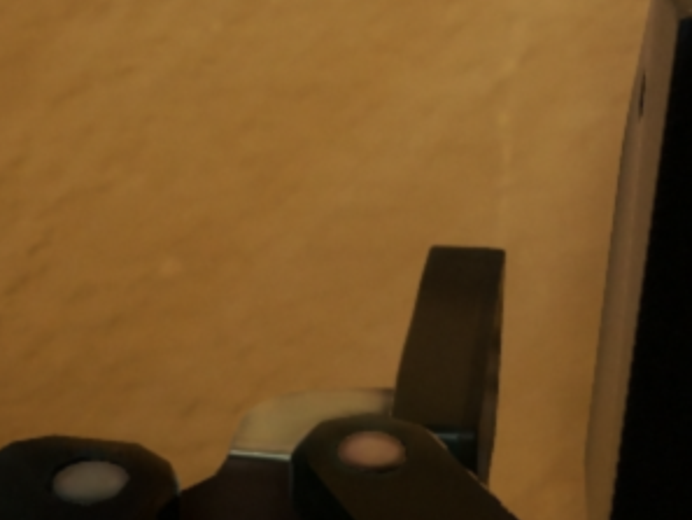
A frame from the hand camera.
Can you tell how far point [38, 106] is from the camera?
(a) 0.393 metres
(b) 0.238 metres
(b)

Depth reading at point [213, 318]?
(a) 0.169 metres
(b) 0.247 metres
(b)

Which one is more distant from the lens: point [178, 343] or point [655, 516]?
(a) point [655, 516]
(b) point [178, 343]
(b)

Which one's nearer, point [620, 313] or point [157, 278]?
(a) point [157, 278]
(b) point [620, 313]
(b)

